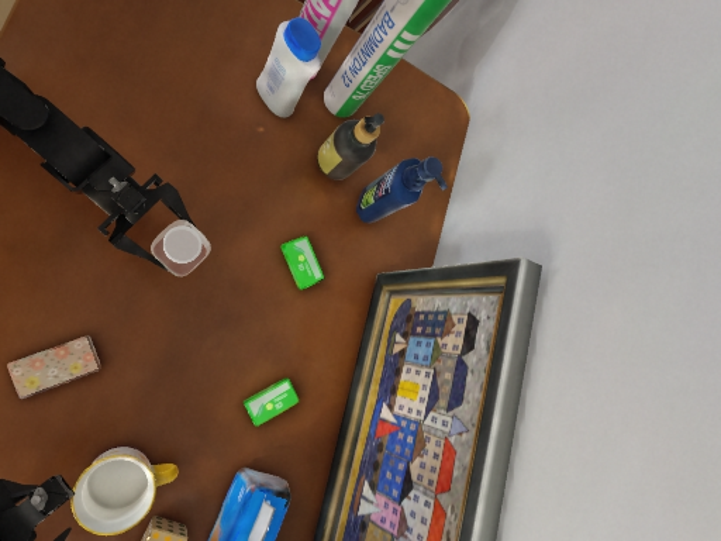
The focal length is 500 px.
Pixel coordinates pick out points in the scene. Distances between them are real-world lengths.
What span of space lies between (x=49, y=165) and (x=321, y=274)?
0.433 metres

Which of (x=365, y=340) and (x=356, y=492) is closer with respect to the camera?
(x=356, y=492)

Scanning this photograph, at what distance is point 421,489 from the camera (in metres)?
0.682

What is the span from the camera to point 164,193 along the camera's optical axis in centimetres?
65.9

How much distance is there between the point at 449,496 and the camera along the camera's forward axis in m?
0.635

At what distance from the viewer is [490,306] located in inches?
26.72

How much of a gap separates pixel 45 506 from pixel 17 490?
0.094 meters

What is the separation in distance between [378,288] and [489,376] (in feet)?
1.112

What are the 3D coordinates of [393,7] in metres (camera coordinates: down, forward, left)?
(-0.343, 0.652, -0.043)

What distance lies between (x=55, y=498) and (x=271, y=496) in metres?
0.357

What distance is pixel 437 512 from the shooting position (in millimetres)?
645

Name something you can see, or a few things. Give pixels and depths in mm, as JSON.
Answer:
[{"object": "white lotion bottle", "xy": [300, 51], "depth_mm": 717}, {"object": "dark blue bottle", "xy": [379, 202], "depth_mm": 844}, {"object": "floral rectangular case", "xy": [72, 365], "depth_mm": 726}, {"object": "dark grey pump bottle", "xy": [330, 162], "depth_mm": 867}, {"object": "white mug", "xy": [110, 502], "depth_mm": 735}]

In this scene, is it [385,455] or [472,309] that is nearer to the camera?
[472,309]

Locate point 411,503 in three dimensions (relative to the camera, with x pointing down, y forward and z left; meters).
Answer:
(0.322, 0.690, -0.071)

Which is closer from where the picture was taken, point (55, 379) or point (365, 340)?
point (55, 379)

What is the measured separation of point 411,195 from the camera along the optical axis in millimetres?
789

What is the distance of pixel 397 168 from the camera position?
0.798m

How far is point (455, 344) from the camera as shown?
71.5cm
